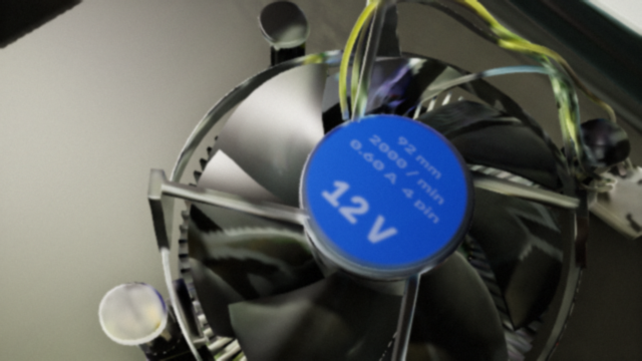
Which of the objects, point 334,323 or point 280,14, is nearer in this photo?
point 334,323

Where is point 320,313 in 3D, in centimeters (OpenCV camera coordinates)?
(0.0, 2.5, 13.2)

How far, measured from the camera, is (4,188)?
193 millimetres

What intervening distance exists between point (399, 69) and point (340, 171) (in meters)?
0.036

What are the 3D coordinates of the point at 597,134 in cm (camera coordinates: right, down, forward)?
(6.4, -1.1, 16.2)

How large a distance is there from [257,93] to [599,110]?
4.29 inches

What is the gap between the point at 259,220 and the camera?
0.459ft

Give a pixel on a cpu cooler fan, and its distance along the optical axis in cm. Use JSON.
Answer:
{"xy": [284, 250], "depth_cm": 14.0}

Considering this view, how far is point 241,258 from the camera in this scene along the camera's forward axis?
0.141 m

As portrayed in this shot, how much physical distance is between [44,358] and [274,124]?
0.085m

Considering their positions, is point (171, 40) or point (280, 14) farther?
point (171, 40)

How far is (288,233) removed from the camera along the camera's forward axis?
0.139 m

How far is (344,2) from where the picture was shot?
0.725 feet

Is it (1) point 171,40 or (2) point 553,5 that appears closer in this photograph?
(2) point 553,5

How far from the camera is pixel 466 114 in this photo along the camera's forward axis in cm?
16.2

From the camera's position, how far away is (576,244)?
5.78 inches

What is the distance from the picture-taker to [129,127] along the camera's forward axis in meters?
0.201

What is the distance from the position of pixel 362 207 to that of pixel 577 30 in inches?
3.81
